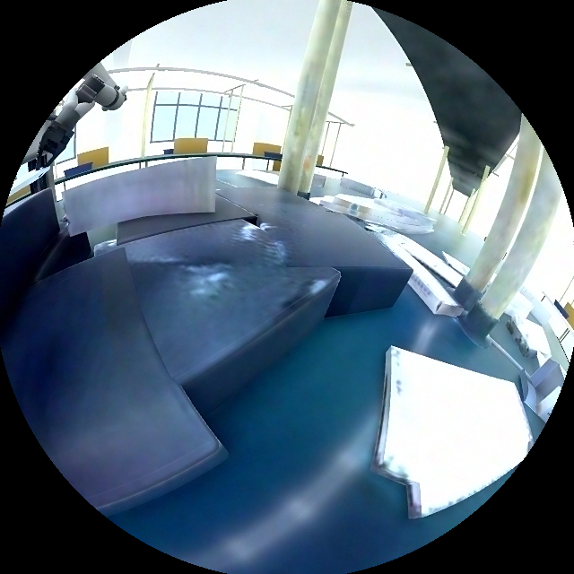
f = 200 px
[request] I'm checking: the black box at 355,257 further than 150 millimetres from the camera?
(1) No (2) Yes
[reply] (1)
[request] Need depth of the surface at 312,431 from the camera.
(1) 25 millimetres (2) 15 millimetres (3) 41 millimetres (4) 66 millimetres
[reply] (4)
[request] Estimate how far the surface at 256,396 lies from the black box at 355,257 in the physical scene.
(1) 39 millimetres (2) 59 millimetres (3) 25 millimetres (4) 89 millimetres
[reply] (4)
